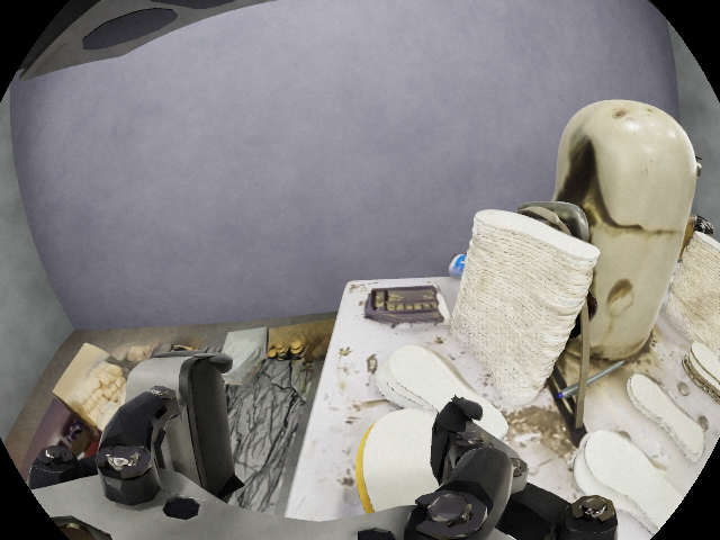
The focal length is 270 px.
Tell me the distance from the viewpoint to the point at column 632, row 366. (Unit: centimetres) 23.9 cm.
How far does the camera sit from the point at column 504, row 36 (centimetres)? 96.8 cm.
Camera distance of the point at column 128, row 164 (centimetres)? 113.5 cm.
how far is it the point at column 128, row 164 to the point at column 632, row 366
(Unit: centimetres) 213.9 cm.
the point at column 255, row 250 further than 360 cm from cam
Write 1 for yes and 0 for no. 0
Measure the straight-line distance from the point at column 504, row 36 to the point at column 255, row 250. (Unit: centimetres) 189.0 cm.
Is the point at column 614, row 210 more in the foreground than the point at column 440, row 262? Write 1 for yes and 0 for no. 1
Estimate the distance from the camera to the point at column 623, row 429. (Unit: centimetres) 17.2 cm.
